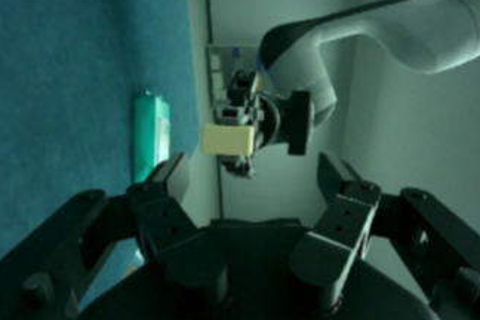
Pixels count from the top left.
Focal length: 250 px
State the lateral offset of the point at (24, 61) with respect to the gripper tips. Report lengths in centimeters. 22.8 centimeters to the left
How far left/right must the TCP travel to sit in line with the yellow block (centimeters)? 1.7 centimeters to the left
Does the point at (27, 51) appear on the right-hand side relative to the gripper? Yes or no? No
quick check: the point at (114, 20) left or right of the tool tip Left
wrist cam: the point at (114, 20) above or below the jaws' center line, how far
Report lengths in centimeters. 11.0 centimeters up
How far does the TCP still need to travel forward to reach the level of the yellow block (centimeters)? 5.8 centimeters
